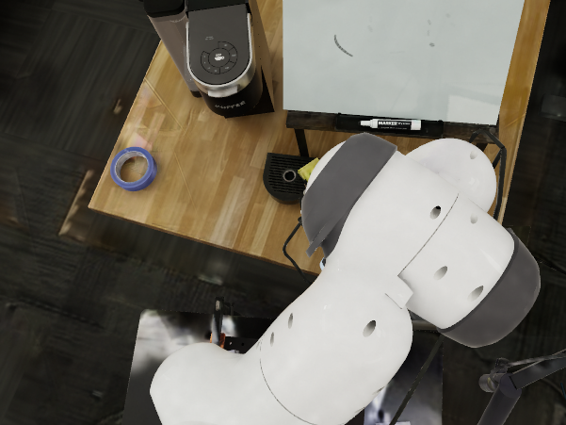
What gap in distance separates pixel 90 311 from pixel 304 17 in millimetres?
1437

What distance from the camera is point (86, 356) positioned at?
6.158ft

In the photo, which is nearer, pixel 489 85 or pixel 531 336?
pixel 489 85

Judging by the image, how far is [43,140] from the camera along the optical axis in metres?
2.182

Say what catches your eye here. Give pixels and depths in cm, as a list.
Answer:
- coffee machine (235, 34): 95.6 cm
- pen (406, 125): 95.9 cm
- blue tape roll (118, 160): 123.2 cm
- small table stand (307, 117): 101.2 cm

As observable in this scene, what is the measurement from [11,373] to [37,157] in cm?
84.4

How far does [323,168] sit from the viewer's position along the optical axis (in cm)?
43.1

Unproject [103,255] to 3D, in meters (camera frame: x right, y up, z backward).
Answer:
(-0.678, -0.165, -1.990)

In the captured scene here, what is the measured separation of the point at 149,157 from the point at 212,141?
0.492 feet

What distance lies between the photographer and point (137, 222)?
4.003ft

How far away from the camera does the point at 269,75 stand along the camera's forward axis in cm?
122.6

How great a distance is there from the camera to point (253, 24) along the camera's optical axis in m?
1.020

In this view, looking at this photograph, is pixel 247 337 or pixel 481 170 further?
pixel 247 337

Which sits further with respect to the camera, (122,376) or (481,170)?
(122,376)

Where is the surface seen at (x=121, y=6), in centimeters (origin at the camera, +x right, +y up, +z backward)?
(-71.3, 90.9, -234.9)

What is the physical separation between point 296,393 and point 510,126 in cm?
95.9

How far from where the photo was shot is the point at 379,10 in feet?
2.913

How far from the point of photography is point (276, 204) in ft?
3.854
